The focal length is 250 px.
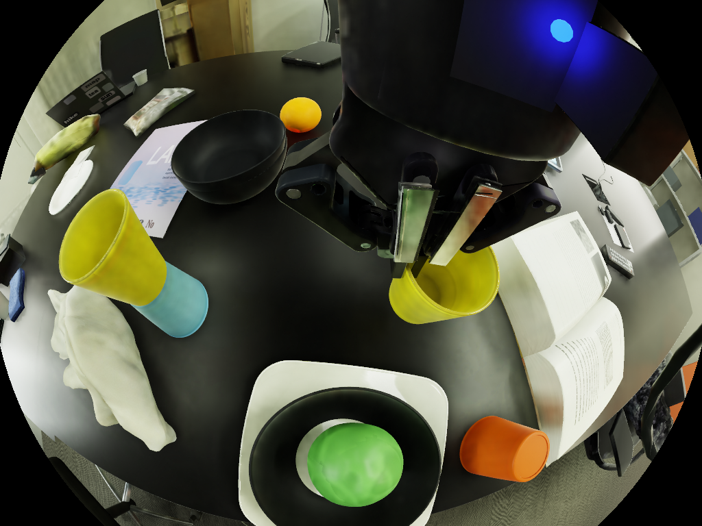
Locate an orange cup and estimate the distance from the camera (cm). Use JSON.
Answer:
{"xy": [502, 448], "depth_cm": 15.8}

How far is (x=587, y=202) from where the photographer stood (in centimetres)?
47.6

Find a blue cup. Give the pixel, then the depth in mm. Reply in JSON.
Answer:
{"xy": [177, 296], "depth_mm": 198}

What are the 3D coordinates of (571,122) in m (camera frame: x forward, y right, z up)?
(0.030, 0.044, 0.028)

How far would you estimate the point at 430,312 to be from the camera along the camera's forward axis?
6.32 inches

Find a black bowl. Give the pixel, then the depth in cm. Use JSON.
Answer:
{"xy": [256, 138], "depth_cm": 34.4}

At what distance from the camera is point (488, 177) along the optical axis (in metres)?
0.07

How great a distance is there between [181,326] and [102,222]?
0.14 metres

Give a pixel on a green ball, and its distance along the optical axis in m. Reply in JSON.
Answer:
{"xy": [366, 468], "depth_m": 0.135}

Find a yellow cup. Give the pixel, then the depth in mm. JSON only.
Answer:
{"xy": [123, 268], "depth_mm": 118}

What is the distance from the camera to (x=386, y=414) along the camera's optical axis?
0.21m

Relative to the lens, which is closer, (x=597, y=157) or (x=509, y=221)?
(x=509, y=221)

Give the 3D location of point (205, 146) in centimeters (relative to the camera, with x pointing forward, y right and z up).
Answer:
(31.8, -23.2, 18.6)

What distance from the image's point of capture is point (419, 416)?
17.9cm

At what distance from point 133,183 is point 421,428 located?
1.892 ft

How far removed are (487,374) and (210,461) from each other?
1.110ft

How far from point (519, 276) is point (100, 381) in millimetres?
480

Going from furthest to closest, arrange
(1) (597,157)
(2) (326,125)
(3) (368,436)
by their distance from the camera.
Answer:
(1) (597,157), (2) (326,125), (3) (368,436)

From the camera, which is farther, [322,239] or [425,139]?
[322,239]

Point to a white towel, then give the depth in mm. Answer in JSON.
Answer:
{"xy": [99, 359], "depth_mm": 146}

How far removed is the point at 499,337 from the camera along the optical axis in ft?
0.91

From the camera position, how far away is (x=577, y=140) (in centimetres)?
72.8

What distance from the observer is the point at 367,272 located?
29.8cm
